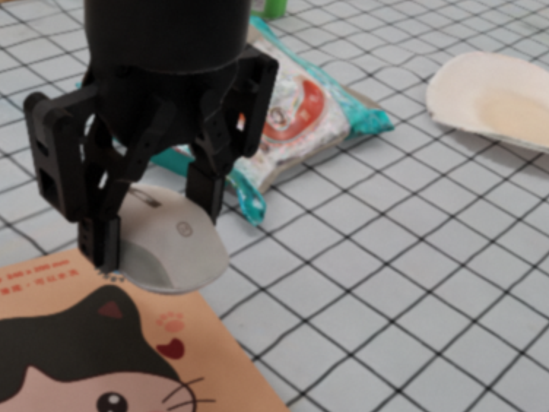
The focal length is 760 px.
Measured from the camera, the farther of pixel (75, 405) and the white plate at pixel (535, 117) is the white plate at pixel (535, 117).
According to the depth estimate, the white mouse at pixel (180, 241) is 399 millimetres from the camera.
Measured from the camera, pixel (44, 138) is 336 millimetres away.
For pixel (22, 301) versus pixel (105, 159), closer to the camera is pixel (105, 159).
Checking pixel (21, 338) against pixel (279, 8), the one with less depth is pixel (21, 338).
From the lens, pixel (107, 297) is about 483 millimetres away.
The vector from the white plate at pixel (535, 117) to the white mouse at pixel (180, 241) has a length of 513 millimetres.
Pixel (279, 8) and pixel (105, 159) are 567 millimetres apart.
